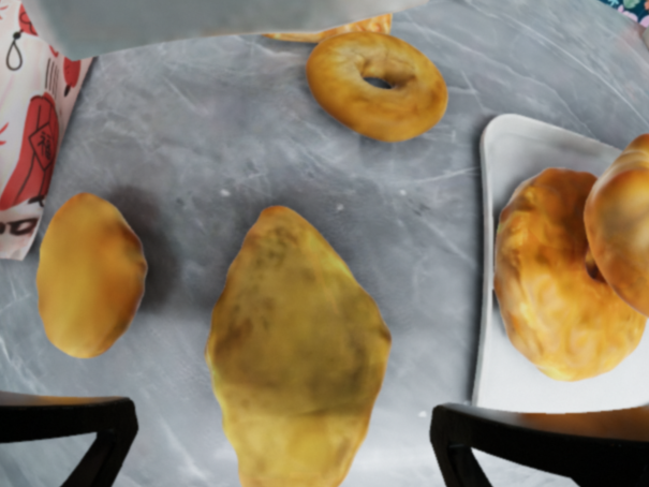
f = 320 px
[request] Exercise: find the lateral displacement from the fingertips to the ring-shaped fake bread located at (410,102).
[reply] right by 70 mm
[request] How far is the ring-shaped fake bread located at (410,102) from where the picture was taken?
[reply] approx. 179 mm
[request] If the jaws kept going straight ahead, would they pass within 30 mm of pixel (190,300)? Reply YES or NO.
[reply] NO
[request] Estimate how far pixel (320,204) sits to the left or right of the gripper tips.
[reply] right by 15 mm
[request] What is the two-direction offset between the gripper axis and the yellow fake bread located at (290,338)?
[reply] right by 1 mm / up by 17 mm
[request] fingertips to the yellow fake bread located at (290,338), forward component along the tool axis only?
[reply] approx. 41 mm
